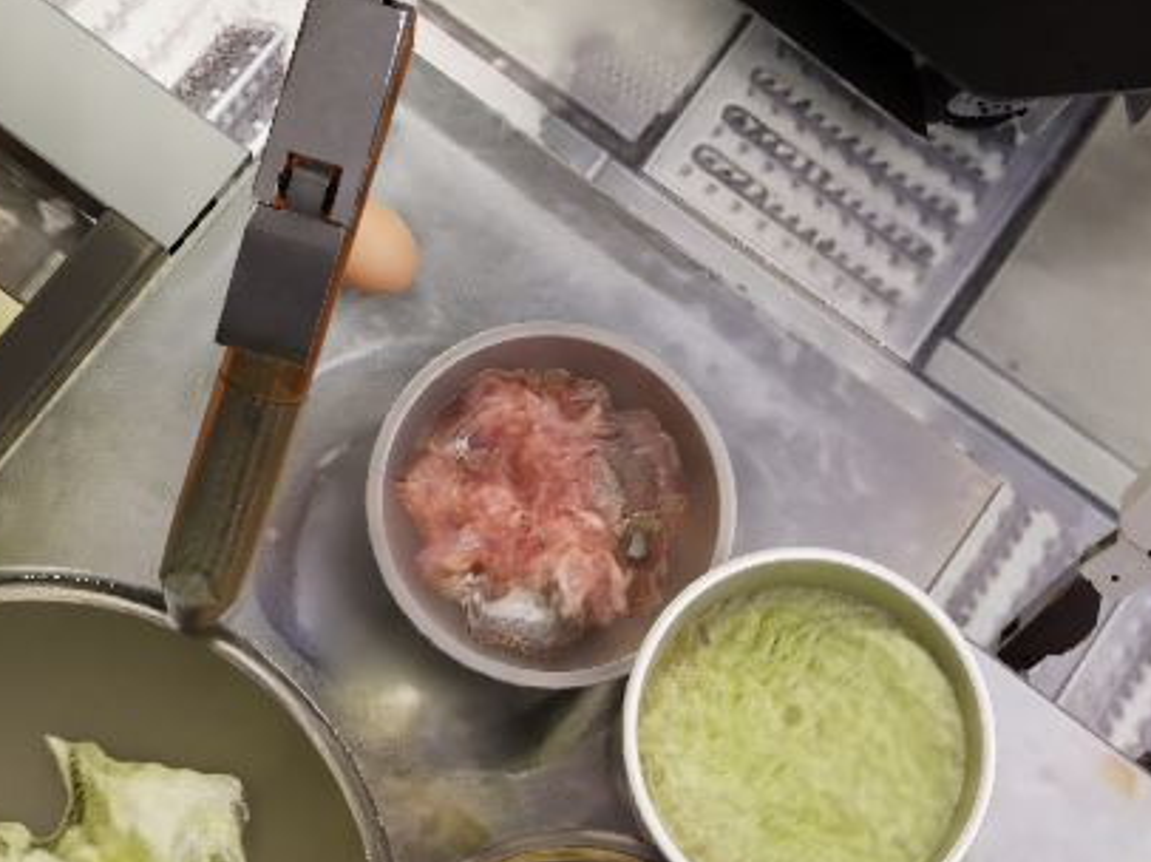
Query: For a two-finger grasp, how wide is the raw meat at pixel <545, 523>? Round it. Write numbers in words.
Result: thirteen centimetres
